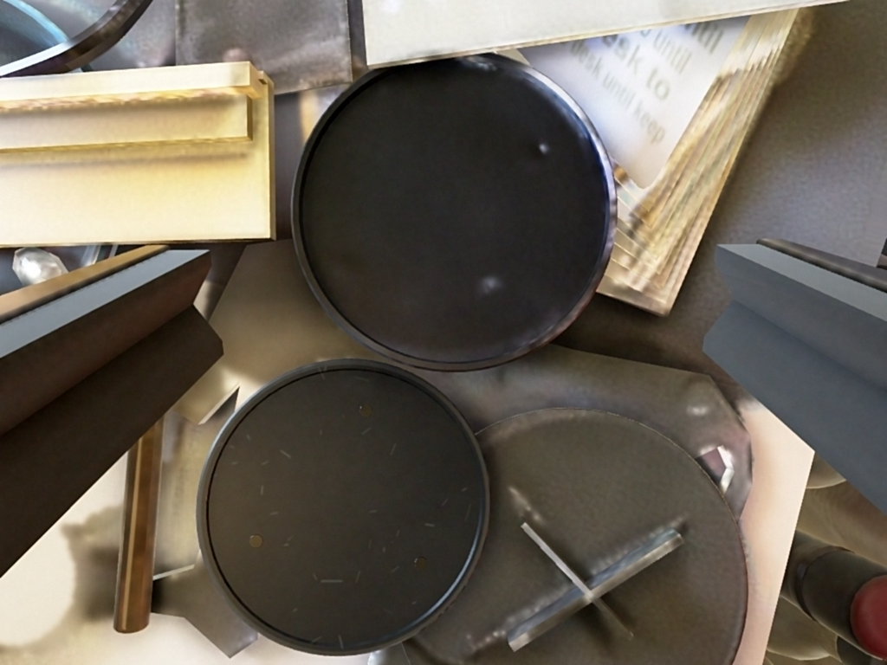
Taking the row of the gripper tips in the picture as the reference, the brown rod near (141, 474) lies below it.
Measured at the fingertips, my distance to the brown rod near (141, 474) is 11 centimetres.
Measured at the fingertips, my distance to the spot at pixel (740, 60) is 9 centimetres.
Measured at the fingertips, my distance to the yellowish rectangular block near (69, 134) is 11 centimetres.
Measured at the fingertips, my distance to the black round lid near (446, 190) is 3 centimetres.
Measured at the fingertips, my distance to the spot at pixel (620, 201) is 6 centimetres.
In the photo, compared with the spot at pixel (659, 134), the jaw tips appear lower.
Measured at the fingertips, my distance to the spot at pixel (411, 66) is 6 centimetres.
